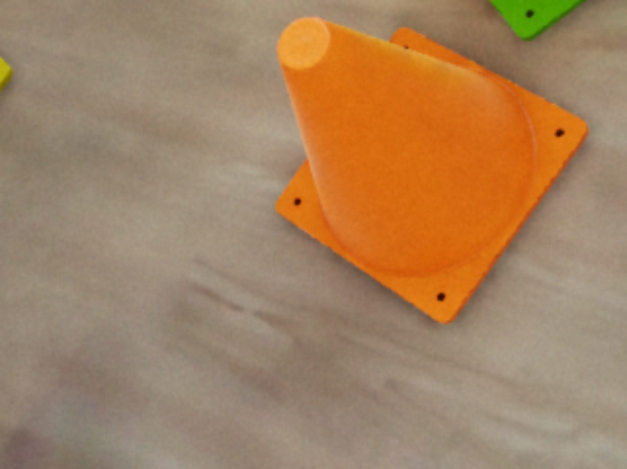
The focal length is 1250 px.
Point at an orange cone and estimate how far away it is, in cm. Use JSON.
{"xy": [409, 182], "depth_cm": 61.0}
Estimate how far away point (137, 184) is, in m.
0.79
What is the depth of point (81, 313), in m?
0.79
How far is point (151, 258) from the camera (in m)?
0.77
